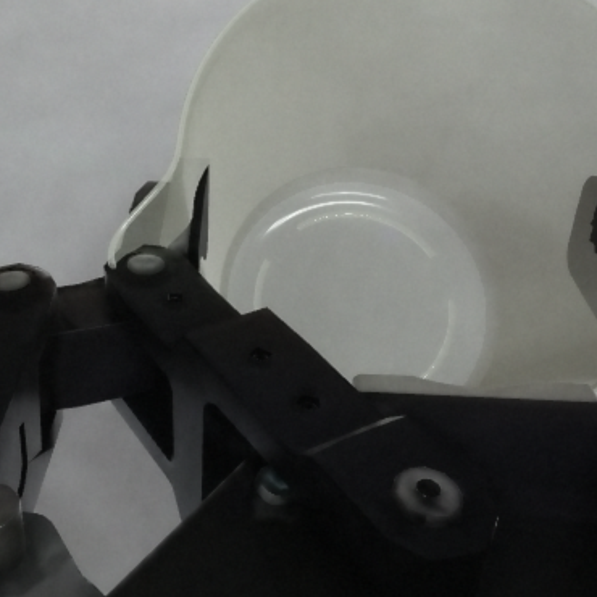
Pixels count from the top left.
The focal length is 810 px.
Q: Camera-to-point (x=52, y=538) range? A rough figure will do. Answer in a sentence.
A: Its depth is about 9cm.
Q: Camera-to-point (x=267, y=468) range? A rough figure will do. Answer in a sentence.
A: Its depth is about 9cm.
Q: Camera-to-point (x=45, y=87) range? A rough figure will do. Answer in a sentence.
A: Its depth is about 25cm.
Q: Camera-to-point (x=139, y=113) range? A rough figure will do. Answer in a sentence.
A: Its depth is about 25cm.
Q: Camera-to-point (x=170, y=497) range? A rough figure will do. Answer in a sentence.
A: Its depth is about 22cm.
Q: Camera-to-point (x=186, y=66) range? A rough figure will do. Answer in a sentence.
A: Its depth is about 26cm.
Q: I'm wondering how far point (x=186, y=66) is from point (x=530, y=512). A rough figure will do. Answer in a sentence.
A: They're about 21cm apart.
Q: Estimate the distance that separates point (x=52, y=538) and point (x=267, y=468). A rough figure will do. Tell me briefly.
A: About 2cm, straight-line.
